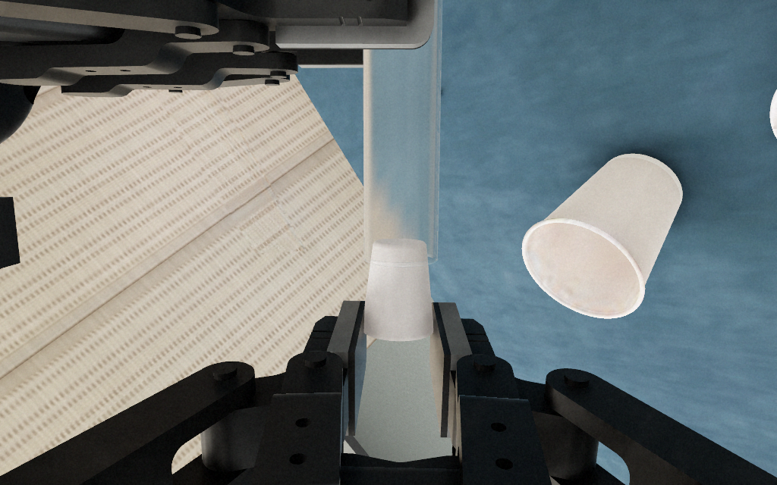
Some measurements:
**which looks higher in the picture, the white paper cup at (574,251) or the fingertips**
the white paper cup at (574,251)

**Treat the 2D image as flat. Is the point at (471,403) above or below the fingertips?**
below

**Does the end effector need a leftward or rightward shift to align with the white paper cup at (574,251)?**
right

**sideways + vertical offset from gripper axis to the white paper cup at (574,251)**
right 11.8 cm and down 2.9 cm

